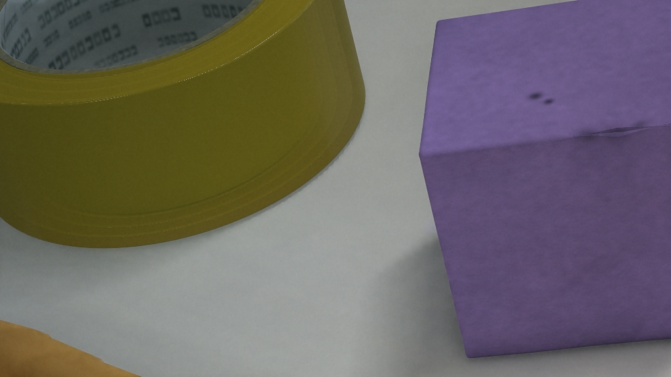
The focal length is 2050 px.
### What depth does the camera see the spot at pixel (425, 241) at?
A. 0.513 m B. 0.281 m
A

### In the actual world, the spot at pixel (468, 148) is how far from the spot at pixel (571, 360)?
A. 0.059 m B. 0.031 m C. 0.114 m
A

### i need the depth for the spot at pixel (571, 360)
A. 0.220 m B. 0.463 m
B

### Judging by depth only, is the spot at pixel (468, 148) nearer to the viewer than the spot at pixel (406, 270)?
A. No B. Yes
B

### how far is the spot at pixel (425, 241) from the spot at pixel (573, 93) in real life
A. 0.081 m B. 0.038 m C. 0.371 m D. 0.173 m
A

